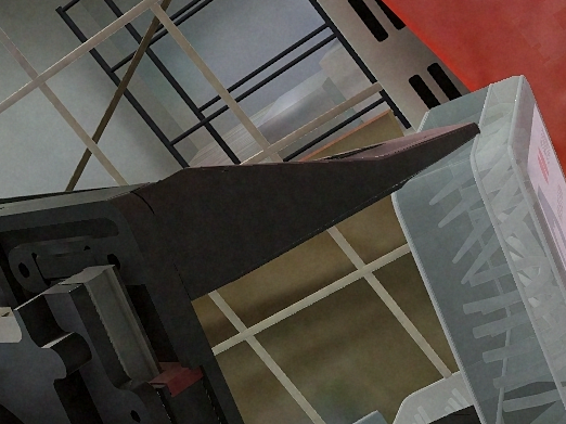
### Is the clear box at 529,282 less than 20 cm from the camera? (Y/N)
N

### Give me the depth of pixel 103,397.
The depth is 25.4 cm.

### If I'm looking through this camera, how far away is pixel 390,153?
Estimated at 28.7 cm.

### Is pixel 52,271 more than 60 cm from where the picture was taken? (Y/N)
N

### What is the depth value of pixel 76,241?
Pixel 76,241 sits about 26.0 cm away.

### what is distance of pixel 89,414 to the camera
Looks like 25.6 cm.

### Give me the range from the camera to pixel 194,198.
25.5 cm or so.

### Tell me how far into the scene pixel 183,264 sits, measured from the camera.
I'd estimate 25.3 cm.

